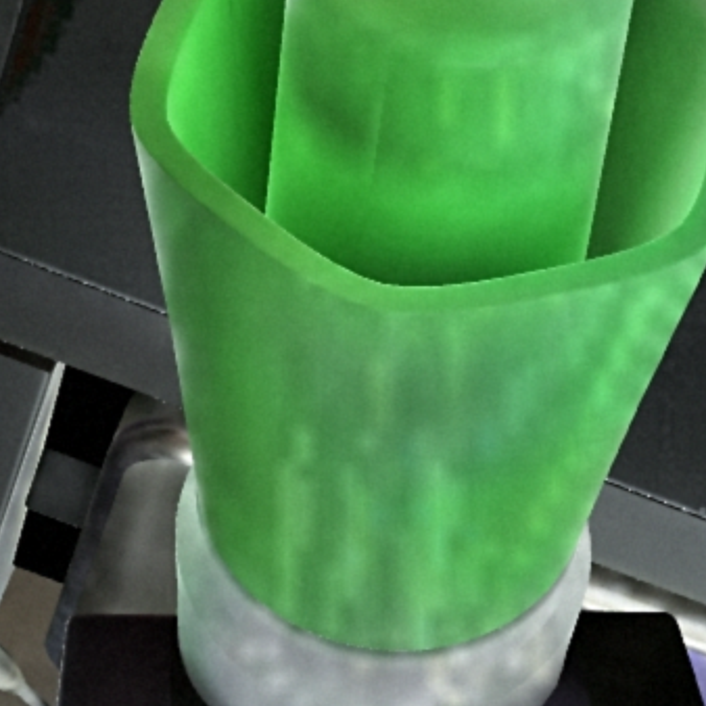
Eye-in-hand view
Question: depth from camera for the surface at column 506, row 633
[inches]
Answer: 2.6

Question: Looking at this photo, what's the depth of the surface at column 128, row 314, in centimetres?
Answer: 25.1

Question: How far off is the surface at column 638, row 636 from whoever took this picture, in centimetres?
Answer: 8.0

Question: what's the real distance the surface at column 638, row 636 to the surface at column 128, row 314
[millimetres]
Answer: 178

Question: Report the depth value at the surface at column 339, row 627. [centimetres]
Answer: 6.4

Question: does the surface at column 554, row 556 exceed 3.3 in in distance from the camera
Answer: no

